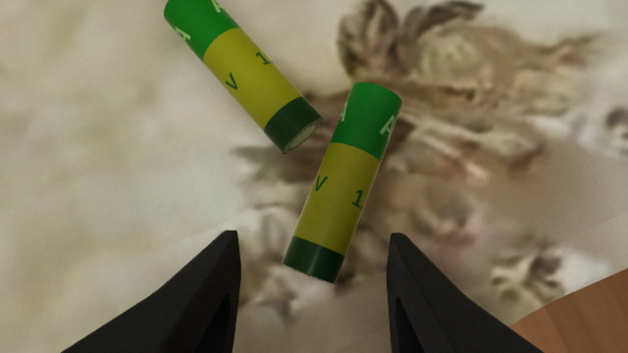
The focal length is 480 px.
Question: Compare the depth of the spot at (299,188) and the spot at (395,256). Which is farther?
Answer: The spot at (299,188)

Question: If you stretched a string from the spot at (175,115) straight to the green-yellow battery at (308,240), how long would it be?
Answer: Approx. 0.053 meters

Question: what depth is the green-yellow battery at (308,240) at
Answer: Approx. 0.112 meters

